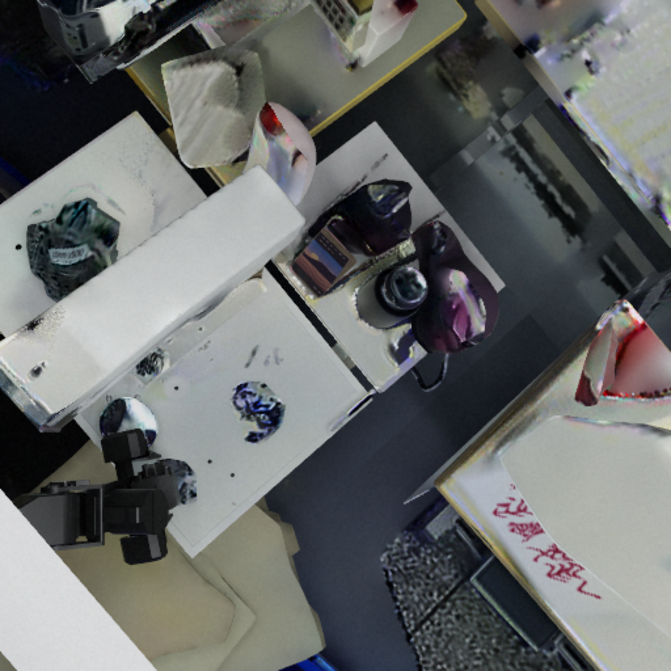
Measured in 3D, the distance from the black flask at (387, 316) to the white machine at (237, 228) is 37 centimetres.
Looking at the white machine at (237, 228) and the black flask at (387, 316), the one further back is the black flask.
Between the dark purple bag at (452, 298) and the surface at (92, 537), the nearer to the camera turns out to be the surface at (92, 537).
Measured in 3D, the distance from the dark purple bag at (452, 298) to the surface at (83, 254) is 57 centimetres.
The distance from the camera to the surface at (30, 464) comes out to 192 centimetres.
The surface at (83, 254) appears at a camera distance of 123 centimetres.
